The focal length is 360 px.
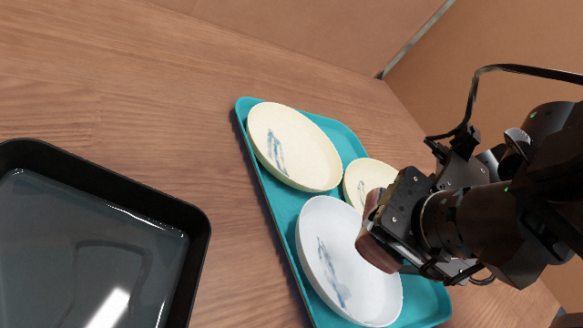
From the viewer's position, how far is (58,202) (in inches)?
12.27

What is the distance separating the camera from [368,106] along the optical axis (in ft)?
3.161

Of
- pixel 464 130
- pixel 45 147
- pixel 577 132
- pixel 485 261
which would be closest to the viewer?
pixel 577 132

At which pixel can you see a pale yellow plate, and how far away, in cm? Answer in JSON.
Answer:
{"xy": [281, 138], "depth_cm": 59.1}

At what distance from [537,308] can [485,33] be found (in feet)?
2.334

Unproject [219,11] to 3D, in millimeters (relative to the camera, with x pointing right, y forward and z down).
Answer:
(-143, 712, -305)

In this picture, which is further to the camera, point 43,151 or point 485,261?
point 43,151

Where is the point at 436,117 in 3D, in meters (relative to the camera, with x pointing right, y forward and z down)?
(0.441, 1.083, -0.143)

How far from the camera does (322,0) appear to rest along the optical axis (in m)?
0.801

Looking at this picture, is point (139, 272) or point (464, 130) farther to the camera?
point (464, 130)

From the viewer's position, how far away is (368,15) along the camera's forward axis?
2.966ft

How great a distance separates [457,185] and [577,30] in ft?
2.668

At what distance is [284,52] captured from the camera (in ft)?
2.814

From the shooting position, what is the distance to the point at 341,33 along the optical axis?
91.5cm

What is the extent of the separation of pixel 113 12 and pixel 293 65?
40.2 centimetres

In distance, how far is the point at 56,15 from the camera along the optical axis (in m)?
0.477

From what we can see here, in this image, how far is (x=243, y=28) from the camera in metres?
0.771

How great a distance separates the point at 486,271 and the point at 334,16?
666 mm
